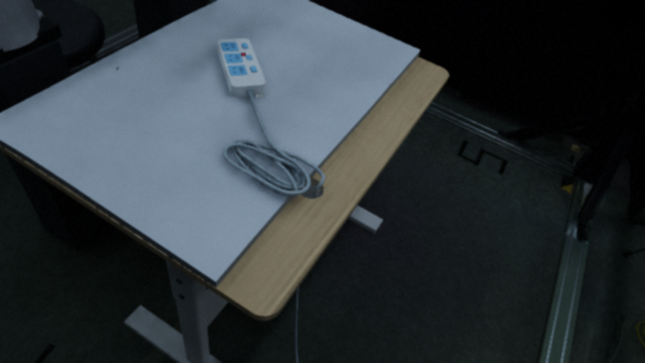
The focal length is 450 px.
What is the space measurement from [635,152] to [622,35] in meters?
0.511

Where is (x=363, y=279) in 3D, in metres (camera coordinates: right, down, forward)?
(0.128, 0.308, 1.407)

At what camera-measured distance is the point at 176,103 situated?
86.3cm

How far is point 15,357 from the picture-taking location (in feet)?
3.634

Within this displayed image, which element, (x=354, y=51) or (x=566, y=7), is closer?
(x=354, y=51)

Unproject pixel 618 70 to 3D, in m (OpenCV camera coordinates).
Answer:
(1.179, -0.444, 1.787)

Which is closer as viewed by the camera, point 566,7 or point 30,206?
point 30,206

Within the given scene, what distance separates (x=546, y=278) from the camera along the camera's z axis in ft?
4.994

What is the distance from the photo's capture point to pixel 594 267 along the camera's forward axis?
1.587 metres

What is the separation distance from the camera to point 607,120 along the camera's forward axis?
1689 millimetres

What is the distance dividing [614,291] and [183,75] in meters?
1.538

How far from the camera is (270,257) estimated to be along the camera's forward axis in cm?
69.2

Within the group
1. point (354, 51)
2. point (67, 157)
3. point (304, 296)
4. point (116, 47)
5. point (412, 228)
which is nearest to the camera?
point (67, 157)

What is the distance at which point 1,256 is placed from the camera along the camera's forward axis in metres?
1.271

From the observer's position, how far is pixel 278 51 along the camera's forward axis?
1.031 metres

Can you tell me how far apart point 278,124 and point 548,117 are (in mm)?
1622

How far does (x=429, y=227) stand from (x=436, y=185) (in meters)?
0.216
